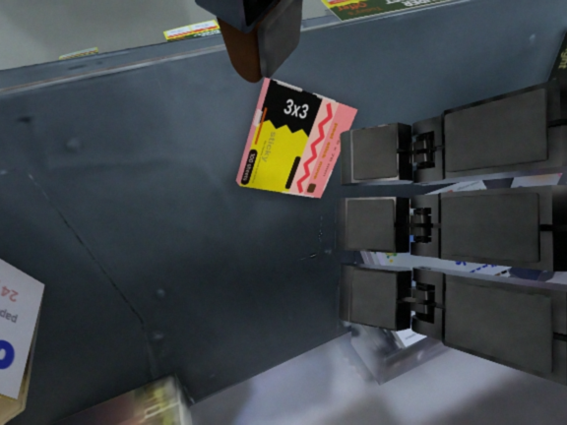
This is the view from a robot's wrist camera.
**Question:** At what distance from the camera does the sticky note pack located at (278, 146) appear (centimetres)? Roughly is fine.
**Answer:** The camera is 21 cm from the sticky note pack located at (278, 146).

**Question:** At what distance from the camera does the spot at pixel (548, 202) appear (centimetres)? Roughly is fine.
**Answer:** The camera is 11 cm from the spot at pixel (548, 202).

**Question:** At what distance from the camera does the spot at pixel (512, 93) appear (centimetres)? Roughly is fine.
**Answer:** The camera is 12 cm from the spot at pixel (512, 93).

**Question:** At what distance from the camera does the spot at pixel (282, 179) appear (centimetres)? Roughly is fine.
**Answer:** The camera is 23 cm from the spot at pixel (282, 179).

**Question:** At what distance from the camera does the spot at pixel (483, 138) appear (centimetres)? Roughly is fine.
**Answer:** The camera is 12 cm from the spot at pixel (483, 138).

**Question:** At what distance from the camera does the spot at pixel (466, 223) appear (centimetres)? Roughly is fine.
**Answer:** The camera is 13 cm from the spot at pixel (466, 223).

